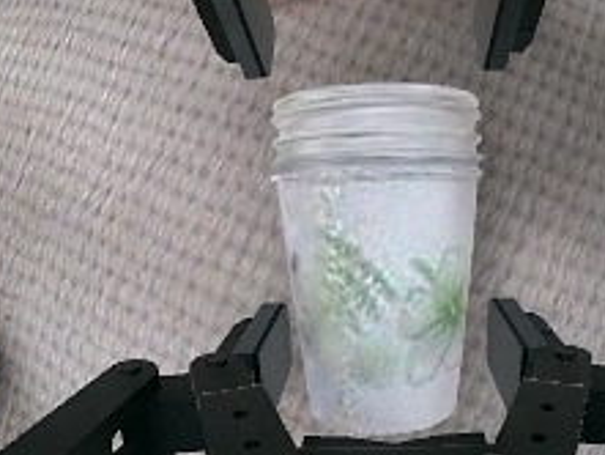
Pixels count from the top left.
In this picture, how far from the camera is the cup at x=420, y=135 (cm)? Answer in JSON.
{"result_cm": 14.0}
Who is nearer to the camera, the surface at x=302, y=94 or the surface at x=535, y=127? Answer in JSON.
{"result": "surface at x=302, y=94"}
how far away is the white cups at x=384, y=302 from the camera in this shot
Report lengths in cm. Answer in JSON.
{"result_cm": 14.5}
Tell me which of the surface at x=379, y=261 and the surface at x=36, y=291 is more distant from the lens. Answer in JSON.
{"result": "surface at x=36, y=291"}
The surface at x=412, y=354 and the surface at x=548, y=239: which is further from the camera? Answer in JSON.
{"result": "surface at x=548, y=239"}
Judging from the image, how far is the cup at x=420, y=135 from the surface at x=535, y=127 (cm)? Answer in JSON.
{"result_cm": 9.0}
The surface at x=36, y=291 is how far from the white cups at x=384, y=302 (cm)? Answer in JSON.
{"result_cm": 17.8}
How far away from the viewer does the surface at x=420, y=228 sit (cm)? Answer in JSON.
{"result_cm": 14.2}
